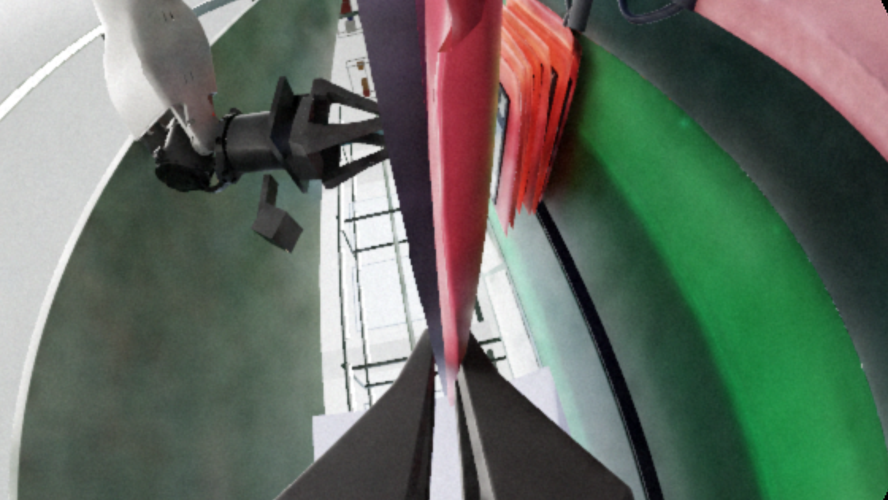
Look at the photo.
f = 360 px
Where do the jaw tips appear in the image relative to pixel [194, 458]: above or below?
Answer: above
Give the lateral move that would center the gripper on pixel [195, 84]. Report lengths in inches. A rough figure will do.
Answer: left 9 inches
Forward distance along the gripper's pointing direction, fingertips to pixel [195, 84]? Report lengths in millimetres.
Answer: 221 millimetres
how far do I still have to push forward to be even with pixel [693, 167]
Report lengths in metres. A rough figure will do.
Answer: 0.14 metres
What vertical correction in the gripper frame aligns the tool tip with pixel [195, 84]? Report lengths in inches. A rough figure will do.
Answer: up 3 inches
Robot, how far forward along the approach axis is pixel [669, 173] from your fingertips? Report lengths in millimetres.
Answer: 162 millimetres
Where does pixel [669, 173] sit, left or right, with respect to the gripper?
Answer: right
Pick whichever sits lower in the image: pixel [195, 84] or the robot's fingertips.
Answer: the robot's fingertips
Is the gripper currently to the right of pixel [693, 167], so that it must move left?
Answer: no
